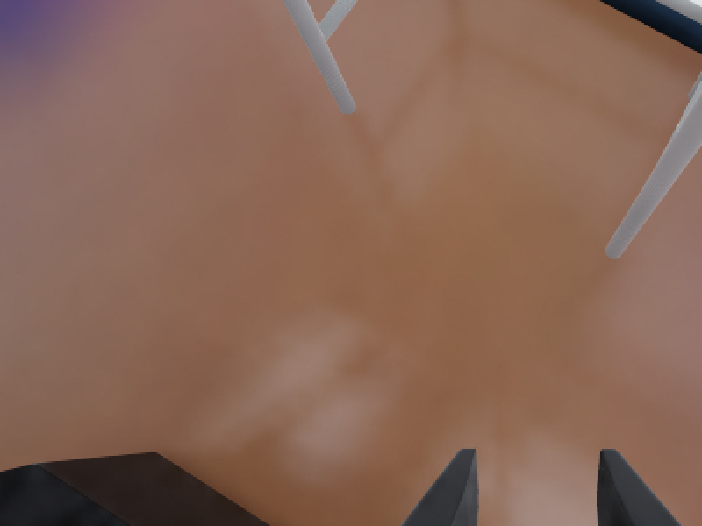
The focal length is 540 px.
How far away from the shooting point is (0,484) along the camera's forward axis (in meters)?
0.709

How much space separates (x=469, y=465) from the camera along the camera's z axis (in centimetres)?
9.0

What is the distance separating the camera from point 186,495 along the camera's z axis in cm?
79.7

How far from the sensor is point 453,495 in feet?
0.262

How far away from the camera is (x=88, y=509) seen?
675 millimetres

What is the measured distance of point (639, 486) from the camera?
2.86 inches

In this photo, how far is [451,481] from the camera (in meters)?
0.085

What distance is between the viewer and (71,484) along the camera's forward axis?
69.4cm
